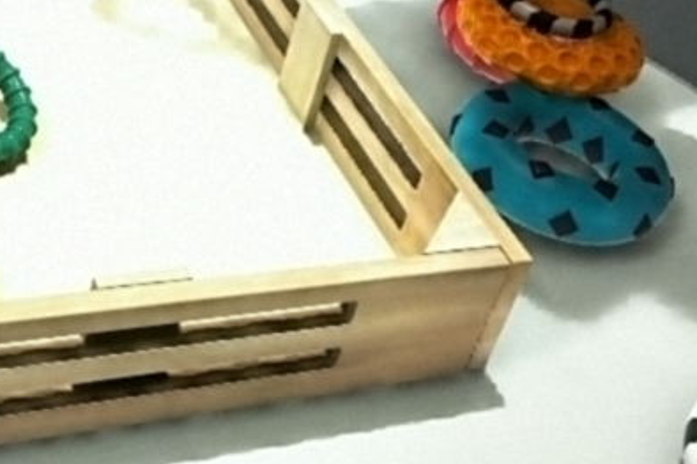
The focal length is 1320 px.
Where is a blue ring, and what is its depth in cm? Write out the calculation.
Pixel: (489, 123)
Edges: (451, 144), (673, 186)
Span in the image = √((673 − 451)² + (186 − 144)²) = 226 px
Physical span ≈ 9.5 cm
Distance from the camera = focal length × physical span ÷ span in the image = 1320 × 9.5 ÷ 226 = 55.5 cm
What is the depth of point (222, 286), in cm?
39.6
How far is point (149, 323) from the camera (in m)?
0.387
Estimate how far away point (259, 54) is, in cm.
60.6
